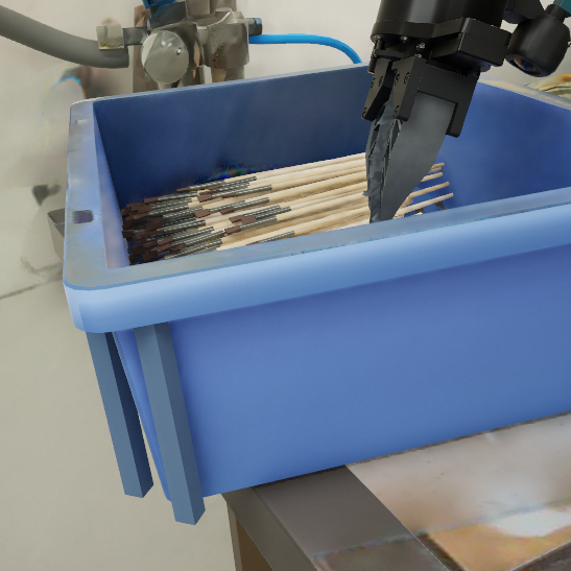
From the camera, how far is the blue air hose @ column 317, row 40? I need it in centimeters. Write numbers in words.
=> eighty-two centimetres
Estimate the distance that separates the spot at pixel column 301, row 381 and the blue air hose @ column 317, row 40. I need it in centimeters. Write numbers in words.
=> fifty-five centimetres
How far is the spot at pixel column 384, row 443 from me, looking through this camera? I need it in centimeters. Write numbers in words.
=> thirty-eight centimetres
